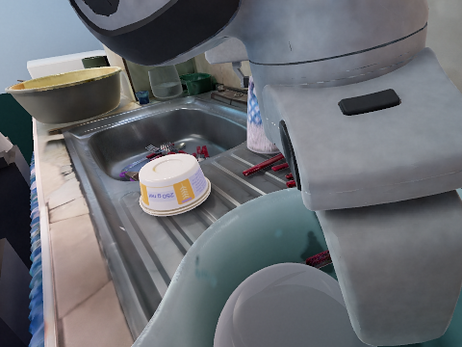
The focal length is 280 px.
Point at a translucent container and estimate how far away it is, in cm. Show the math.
Location: (166, 84)
Opposite edges: (151, 85), (179, 78)
Apparent size = √((179 - 151)² + (85 - 78)²) = 29 px
Actual size ≈ 9.9 cm
Depth = focal length · actual size / apparent size = 280 · 9.9 / 29 = 95.6 cm
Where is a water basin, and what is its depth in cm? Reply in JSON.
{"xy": [30, 84], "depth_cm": 89.3}
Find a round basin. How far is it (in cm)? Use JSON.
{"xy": [94, 97], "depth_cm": 80.3}
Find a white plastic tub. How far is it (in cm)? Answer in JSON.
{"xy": [162, 180], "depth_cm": 37.3}
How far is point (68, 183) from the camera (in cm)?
48.2
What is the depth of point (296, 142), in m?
0.103
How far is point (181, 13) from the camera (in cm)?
11.5
